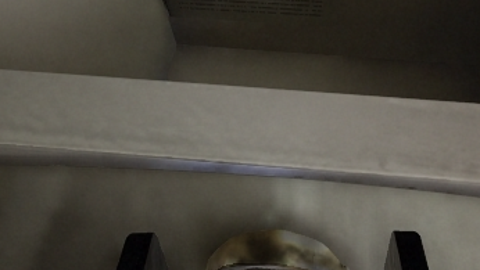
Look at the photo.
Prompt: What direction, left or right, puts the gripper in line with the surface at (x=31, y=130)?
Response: left

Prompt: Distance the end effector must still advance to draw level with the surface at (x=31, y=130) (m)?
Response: 0.047

